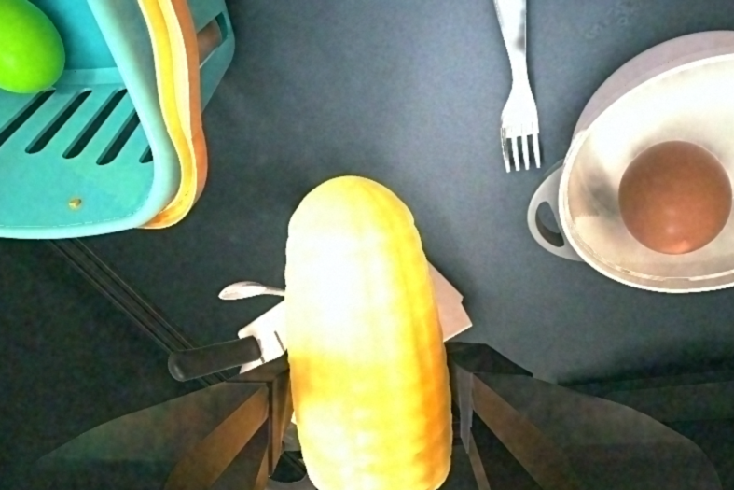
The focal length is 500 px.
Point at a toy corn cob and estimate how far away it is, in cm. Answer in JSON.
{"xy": [352, 405], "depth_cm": 11.1}
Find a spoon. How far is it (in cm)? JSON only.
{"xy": [252, 287], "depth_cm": 32.3}
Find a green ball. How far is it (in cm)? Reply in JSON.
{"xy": [3, 42], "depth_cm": 28.1}
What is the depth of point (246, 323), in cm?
47.6
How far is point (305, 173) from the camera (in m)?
0.340
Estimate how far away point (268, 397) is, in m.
0.118
